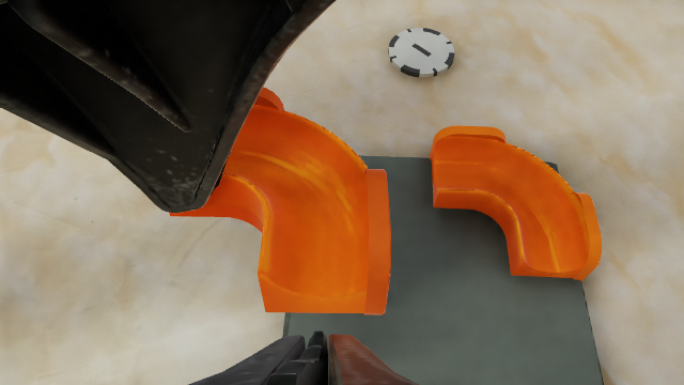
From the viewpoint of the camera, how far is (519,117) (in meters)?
0.292

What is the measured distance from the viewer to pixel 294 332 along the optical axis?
212 millimetres

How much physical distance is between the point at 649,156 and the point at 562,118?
0.157 feet

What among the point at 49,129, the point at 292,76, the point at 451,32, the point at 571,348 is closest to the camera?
the point at 49,129

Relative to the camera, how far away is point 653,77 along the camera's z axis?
308 mm

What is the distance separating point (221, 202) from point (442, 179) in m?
0.125

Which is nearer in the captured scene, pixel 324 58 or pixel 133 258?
pixel 133 258

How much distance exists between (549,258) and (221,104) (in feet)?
0.542

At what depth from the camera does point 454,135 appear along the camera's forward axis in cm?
24.7

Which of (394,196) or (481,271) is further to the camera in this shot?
(394,196)

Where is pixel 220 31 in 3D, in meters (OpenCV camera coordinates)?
(-0.023, -0.031, 0.100)

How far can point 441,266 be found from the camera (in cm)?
22.7

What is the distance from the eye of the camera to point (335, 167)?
156 mm

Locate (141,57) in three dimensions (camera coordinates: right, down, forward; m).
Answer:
(-0.040, -0.027, 0.105)

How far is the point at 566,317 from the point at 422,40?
184 millimetres

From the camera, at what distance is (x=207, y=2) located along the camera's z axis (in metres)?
0.095

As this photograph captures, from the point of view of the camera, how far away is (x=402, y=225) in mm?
238

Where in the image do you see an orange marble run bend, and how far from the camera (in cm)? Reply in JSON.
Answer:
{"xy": [333, 199], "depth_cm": 15.2}
